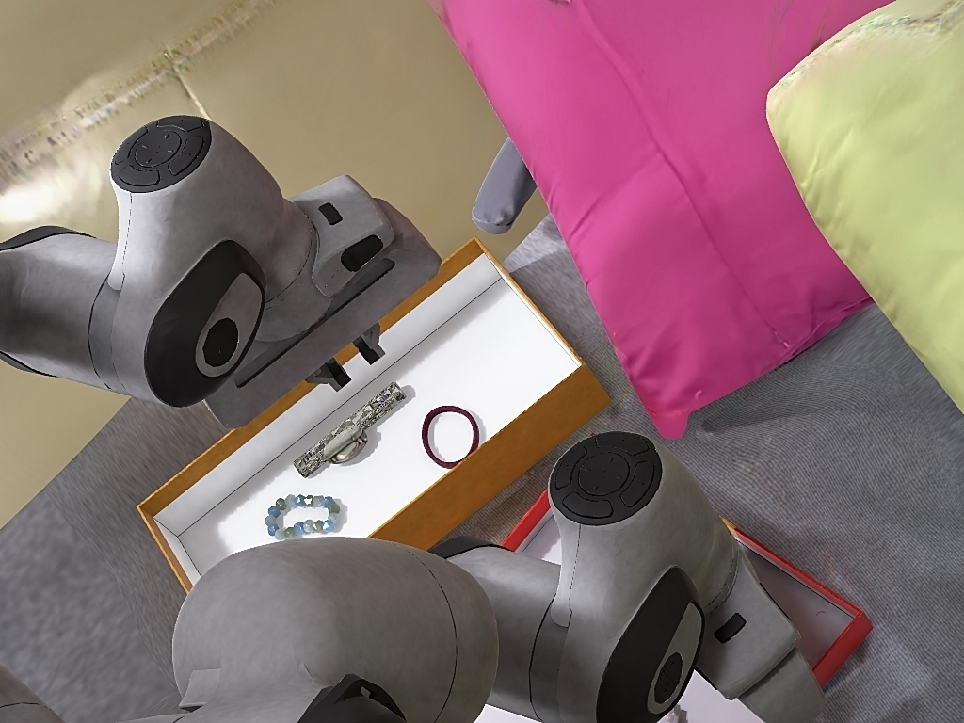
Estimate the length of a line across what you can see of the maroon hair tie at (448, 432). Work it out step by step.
True size ≈ 4.8 cm
Endpoints: (426, 451), (471, 415)
Size in pixels = √((471 - 426)² + (451 - 415)²) = 58 px
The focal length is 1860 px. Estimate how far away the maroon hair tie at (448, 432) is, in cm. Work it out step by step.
Distance from the camera = focal length · true size / size in pixels = 1860 · 4.8 / 58 = 153.9 cm
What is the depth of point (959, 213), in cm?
127.3
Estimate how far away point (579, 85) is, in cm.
142.0
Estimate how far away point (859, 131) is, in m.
1.300
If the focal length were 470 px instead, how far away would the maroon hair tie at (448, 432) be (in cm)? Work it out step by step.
Distance from the camera = focal length · true size / size in pixels = 470 · 4.8 / 58 = 38.9 cm
